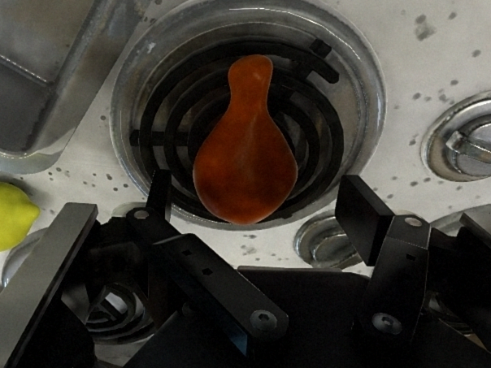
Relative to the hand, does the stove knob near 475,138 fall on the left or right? right
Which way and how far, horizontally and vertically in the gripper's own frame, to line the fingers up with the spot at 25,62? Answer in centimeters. 13.7 left, 3.9 up
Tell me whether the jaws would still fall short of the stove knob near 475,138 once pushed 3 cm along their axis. No.
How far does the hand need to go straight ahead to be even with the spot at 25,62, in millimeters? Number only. 93
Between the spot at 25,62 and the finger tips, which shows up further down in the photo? The finger tips.
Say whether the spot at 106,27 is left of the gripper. Yes.
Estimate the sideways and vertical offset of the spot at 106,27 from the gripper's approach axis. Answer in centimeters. 6.4 left, 6.6 up
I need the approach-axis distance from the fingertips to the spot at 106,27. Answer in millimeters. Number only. 14
